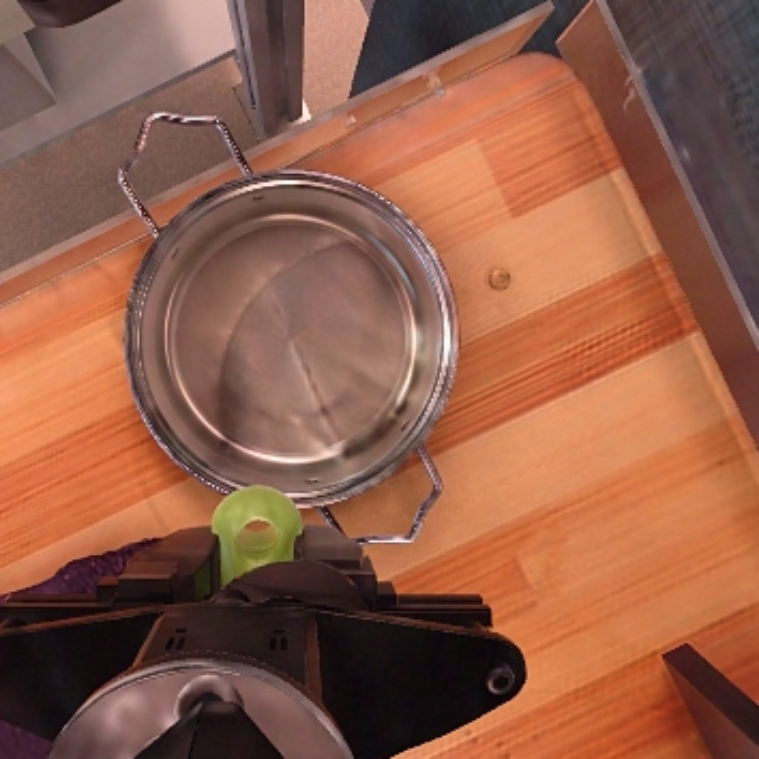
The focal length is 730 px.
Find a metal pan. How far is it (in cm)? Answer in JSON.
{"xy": [333, 281], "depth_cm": 24.1}
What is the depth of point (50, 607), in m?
0.15
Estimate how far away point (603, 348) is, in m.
0.24
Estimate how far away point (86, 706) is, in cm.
8.4
